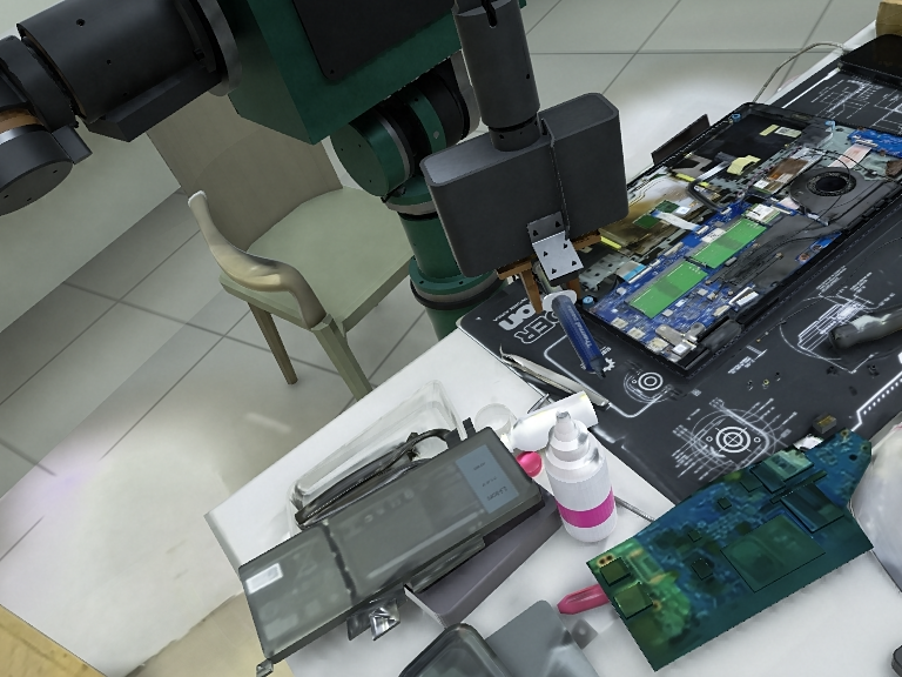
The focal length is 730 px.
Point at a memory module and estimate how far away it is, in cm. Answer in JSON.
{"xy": [671, 286], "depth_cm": 65.3}
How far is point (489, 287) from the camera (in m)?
1.011
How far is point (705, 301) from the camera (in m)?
0.632
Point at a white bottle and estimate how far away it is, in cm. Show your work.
Position in the image: (581, 510)
Endpoints: (552, 488), (609, 474)
Size in the image = sqrt((609 - 552)**2 + (488 - 474)**2) = 59 px
Real size ~ 3.9 cm
Depth = focal length * real size / size in the image = 730 * 3.9 / 59 = 48.3 cm
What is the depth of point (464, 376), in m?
0.672
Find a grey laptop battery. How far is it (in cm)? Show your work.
Position in the image: (315, 588)
Endpoints: (258, 635), (520, 464)
Size in the image = sqrt((520 - 258)**2 + (635 - 464)**2) = 313 px
Real size ~ 20.7 cm
Depth = focal length * real size / size in the image = 730 * 20.7 / 313 = 48.3 cm
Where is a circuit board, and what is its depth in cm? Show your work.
Position in the image: (693, 570)
Endpoints: (715, 479), (783, 599)
Size in the image = sqrt((783 - 715)**2 + (599 - 479)**2) = 138 px
Real size ~ 8.9 cm
Depth = focal length * real size / size in the image = 730 * 8.9 / 138 = 47.1 cm
